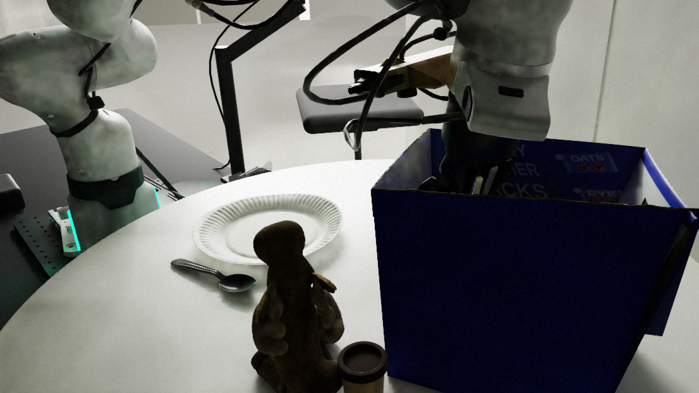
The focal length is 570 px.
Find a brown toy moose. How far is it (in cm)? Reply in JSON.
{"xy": [285, 369], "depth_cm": 54.1}
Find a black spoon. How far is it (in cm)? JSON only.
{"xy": [228, 284], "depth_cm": 75.5}
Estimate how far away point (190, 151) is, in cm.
152.0
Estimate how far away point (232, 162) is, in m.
1.306
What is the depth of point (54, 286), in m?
0.756
